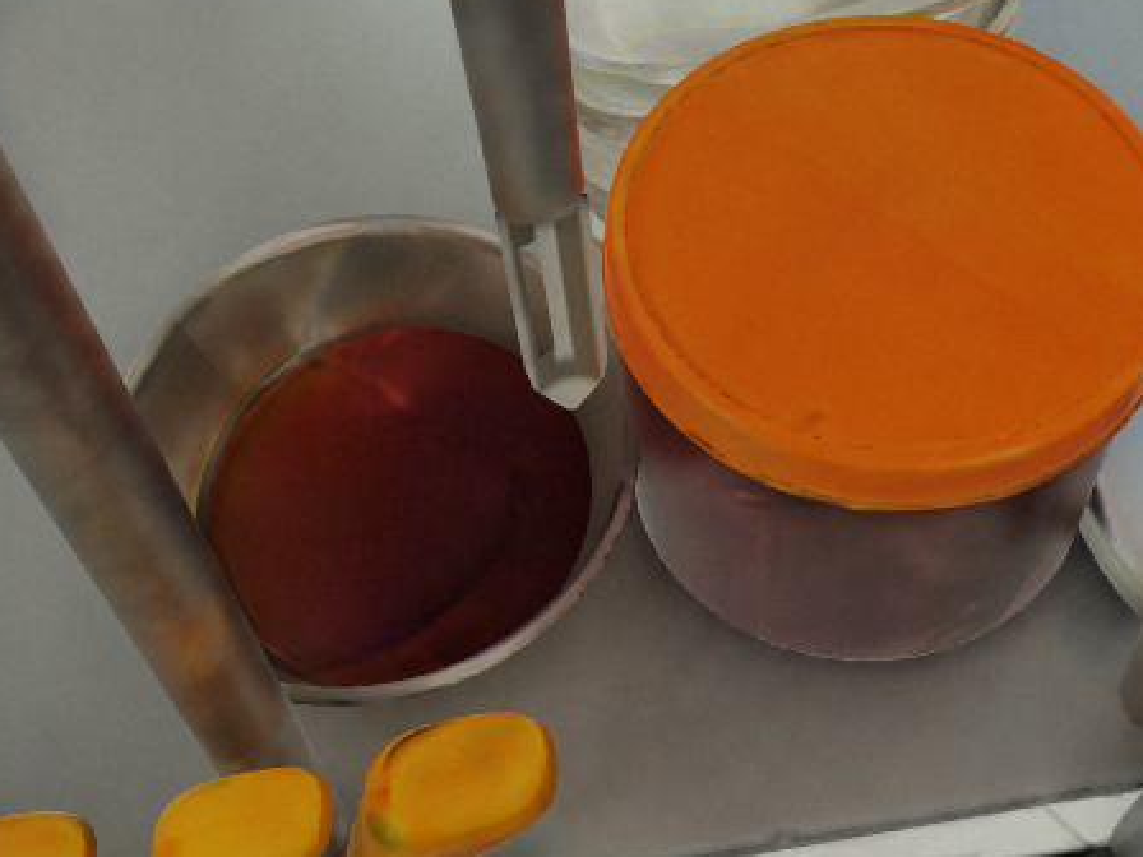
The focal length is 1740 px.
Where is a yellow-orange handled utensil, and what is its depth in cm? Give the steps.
Position in the image: (213, 848)
Opposite edges: (153, 836), (331, 836)
Apparent size = 331 - 153 = 178 px
True size ≈ 4.1 cm
Depth = focal length * true size / apparent size = 1740 * 4.1 / 178 = 40.1 cm
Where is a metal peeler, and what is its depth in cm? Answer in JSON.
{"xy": [514, 90], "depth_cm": 26.6}
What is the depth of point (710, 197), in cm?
45.1
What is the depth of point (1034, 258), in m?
0.428
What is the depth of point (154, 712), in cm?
53.8
